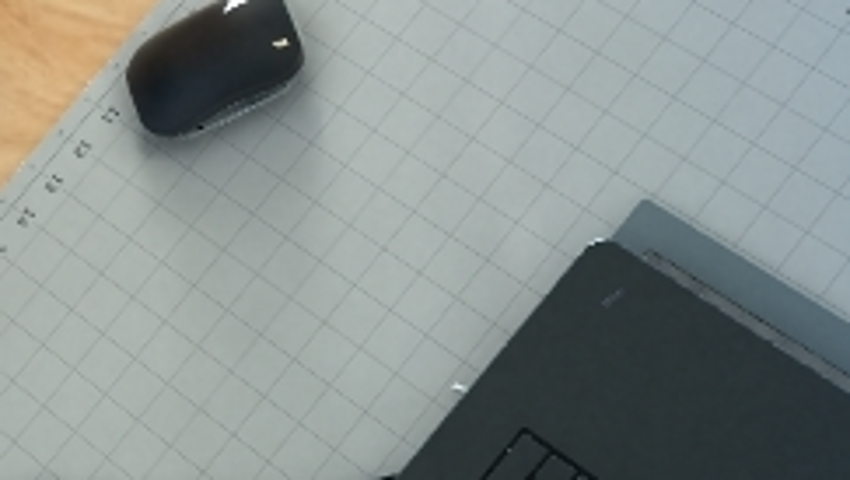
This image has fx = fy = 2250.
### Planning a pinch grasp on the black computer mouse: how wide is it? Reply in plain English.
Roughly 0.06 m.

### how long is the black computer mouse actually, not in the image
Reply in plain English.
Around 0.10 m, longest side.

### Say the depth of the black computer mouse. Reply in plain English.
The black computer mouse sits about 1.23 m away.

